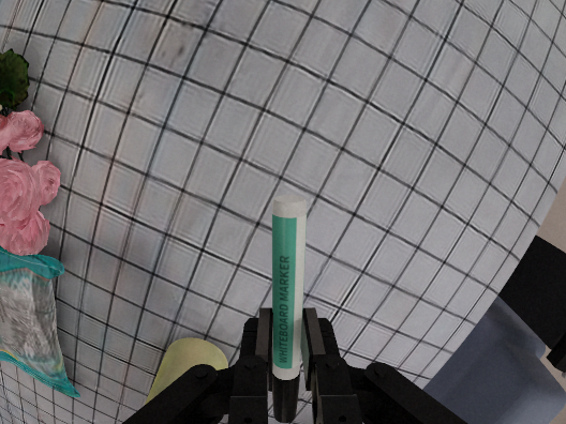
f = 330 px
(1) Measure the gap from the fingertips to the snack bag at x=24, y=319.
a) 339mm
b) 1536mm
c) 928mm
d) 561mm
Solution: a
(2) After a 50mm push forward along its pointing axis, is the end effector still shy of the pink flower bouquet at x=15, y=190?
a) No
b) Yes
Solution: b
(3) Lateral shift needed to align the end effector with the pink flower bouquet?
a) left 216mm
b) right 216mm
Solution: a
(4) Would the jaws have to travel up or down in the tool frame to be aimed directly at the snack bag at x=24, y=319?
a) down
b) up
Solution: a
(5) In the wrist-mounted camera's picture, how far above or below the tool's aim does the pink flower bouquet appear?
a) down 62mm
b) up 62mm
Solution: b
